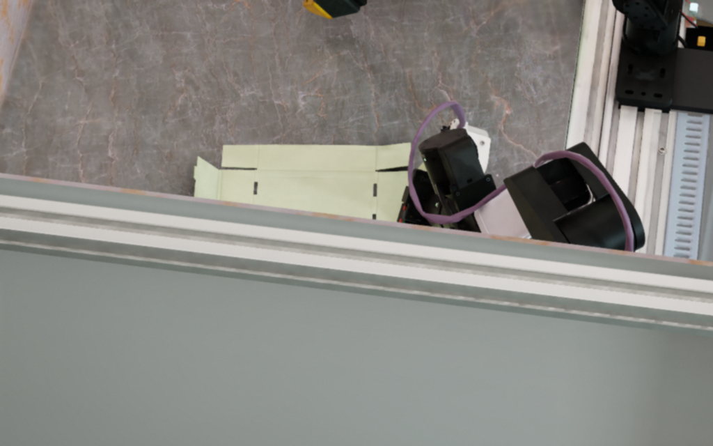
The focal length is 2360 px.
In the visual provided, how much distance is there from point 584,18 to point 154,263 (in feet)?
4.59

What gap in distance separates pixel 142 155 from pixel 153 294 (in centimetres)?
105.7

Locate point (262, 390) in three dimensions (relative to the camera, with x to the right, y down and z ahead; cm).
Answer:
(-7.8, 13.8, 194.0)

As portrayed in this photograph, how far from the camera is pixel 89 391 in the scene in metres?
1.99

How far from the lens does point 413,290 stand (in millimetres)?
1699

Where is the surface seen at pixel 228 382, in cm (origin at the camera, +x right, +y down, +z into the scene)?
(-10.5, 13.1, 193.7)

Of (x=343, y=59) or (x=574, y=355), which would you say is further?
(x=343, y=59)

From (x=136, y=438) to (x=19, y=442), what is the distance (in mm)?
115

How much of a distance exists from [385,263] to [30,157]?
1.26m

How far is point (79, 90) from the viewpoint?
9.649ft

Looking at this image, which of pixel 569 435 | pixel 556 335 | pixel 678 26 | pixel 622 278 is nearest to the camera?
pixel 622 278

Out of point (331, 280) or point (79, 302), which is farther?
point (79, 302)

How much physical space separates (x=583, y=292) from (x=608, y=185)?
614 millimetres

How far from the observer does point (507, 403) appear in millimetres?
1893

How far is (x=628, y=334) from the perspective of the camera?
1778mm

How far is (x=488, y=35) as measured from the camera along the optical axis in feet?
9.77

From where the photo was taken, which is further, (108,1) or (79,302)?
(108,1)

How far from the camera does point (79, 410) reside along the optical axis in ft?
6.62

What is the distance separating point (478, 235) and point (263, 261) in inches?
6.17

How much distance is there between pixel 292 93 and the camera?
2.93 metres

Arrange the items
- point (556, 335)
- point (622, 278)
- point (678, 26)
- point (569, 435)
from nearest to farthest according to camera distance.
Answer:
1. point (622, 278)
2. point (556, 335)
3. point (569, 435)
4. point (678, 26)

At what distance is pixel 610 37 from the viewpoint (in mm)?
2997

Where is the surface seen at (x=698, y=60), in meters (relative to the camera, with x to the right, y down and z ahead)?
(0.426, -0.201, 2.936)
